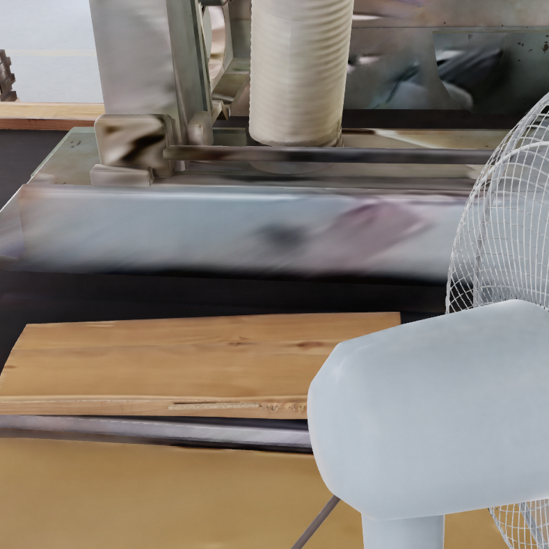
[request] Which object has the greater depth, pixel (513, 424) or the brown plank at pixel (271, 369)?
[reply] The brown plank at pixel (271, 369).
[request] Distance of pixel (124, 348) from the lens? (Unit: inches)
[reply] 46 inches.
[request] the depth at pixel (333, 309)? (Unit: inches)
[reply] 49 inches.
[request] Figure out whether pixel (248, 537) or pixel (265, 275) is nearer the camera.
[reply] Pixel (248, 537).
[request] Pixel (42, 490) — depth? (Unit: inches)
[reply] 40 inches.
